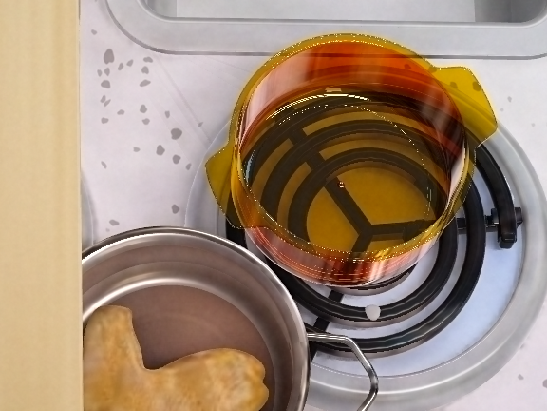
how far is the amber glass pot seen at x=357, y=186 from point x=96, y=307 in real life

10.3 cm

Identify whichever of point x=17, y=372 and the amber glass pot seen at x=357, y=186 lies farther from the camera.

the amber glass pot seen at x=357, y=186

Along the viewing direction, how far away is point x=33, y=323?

45.7 cm

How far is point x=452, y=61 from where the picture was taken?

98.6 cm

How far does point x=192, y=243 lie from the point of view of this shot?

90.5 cm

